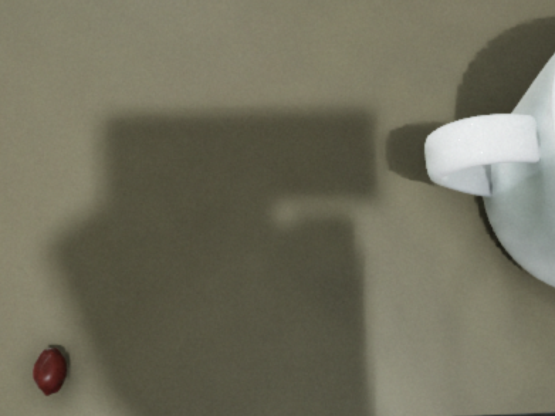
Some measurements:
In the comparison between the point at column 242, row 97 and the cranberry located at column 50, row 368, the closer to the camera is the cranberry located at column 50, row 368.
In the comparison between the point at column 382, row 3 and the point at column 53, row 381, the closer to the camera is the point at column 53, row 381.
In the comparison between the point at column 491, row 399 and the point at column 409, row 34, the closer to the camera is the point at column 491, row 399.
The point at column 280, row 7 has a depth from the camera of 235 millimeters.
Measured in 3D, the distance from the cranberry located at column 50, row 368 to the point at column 359, row 186 is 127 millimeters.
Seen from the camera, the point at column 359, row 186 lies at a depth of 218 millimeters.
